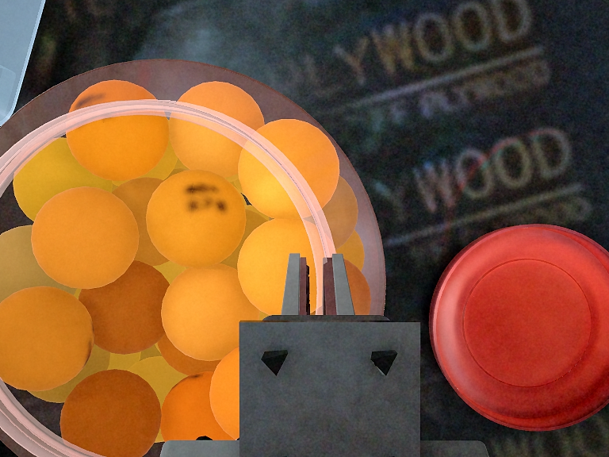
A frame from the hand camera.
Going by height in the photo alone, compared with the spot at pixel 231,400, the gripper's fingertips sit higher.
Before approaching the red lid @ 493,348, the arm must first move 11.7 centimeters to the right and 14.0 centimeters down.
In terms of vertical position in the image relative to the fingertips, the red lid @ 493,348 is further down.
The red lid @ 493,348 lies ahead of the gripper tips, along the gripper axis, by 15.8 centimeters.
